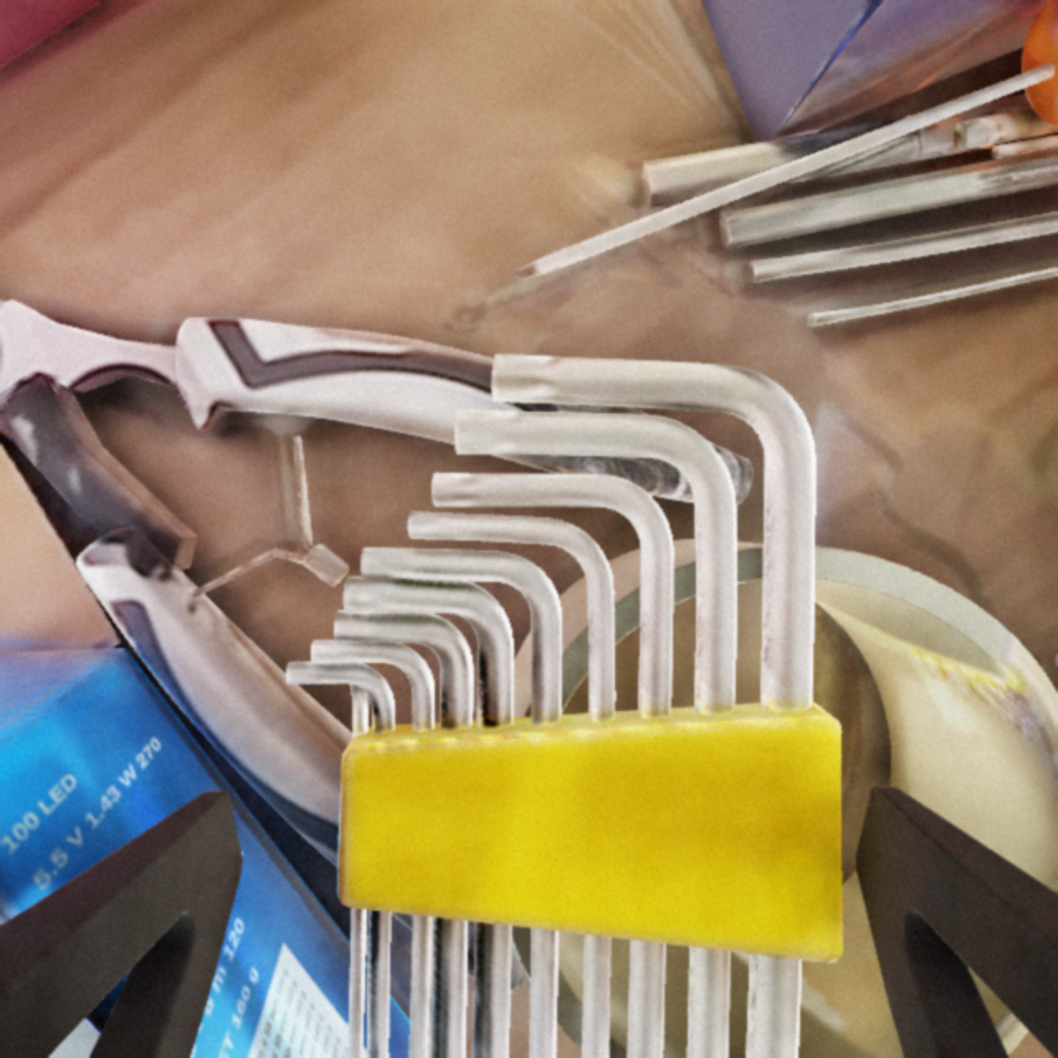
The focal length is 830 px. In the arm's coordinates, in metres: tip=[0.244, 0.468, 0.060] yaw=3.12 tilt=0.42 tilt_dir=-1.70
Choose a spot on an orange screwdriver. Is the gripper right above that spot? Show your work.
Orange screwdriver: pixel (1038, 47)
Spot straight below the gripper: (544, 814)
Offset right in the image ≈ 0.082 m
Offset up in the image ≈ 0.121 m
Image right, in the arm's axes = (cos(yaw), sin(yaw)) = (cos(3.12), sin(3.12)) = (-1.000, 0.022)
Image up, in the arm's axes = (-sin(yaw), cos(yaw)) = (-0.022, -1.000)
Move = offset right × image right + offset up × image up = 0.082 × (-1.000, 0.022) + 0.121 × (-0.022, -1.000) = (-0.085, -0.119) m
Goal = tip + move = (0.244, 0.468) + (-0.085, -0.119) = (0.159, 0.349) m
Distance to move = √((-0.085)² + (-0.119)²) = 0.146 m
Lined up (within 0.02 m)? 0.146 ≥ 0.02, so no
